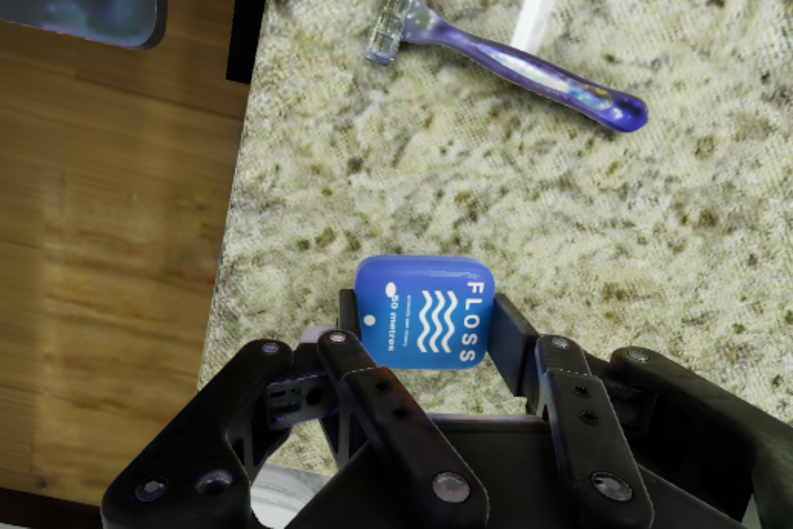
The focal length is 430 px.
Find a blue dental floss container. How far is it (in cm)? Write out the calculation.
Pixel: (435, 334)
Edges: (421, 370), (425, 255)
Apparent size = √((425 - 421)² + (370 - 255)²) = 115 px
True size ≈ 4.4 cm
Distance from the camera = focal length · true size / apparent size = 430 · 4.4 / 115 = 16.5 cm
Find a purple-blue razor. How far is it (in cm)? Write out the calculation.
Pixel: (517, 69)
Edges: (379, 7), (628, 132)
Apparent size = √((628 - 379)² + (132 - 7)²) = 279 px
True size ≈ 11.9 cm
Distance from the camera = focal length · true size / apparent size = 430 · 11.9 / 279 = 18.3 cm
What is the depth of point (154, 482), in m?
0.073
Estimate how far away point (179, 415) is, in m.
0.089
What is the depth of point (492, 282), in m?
0.157
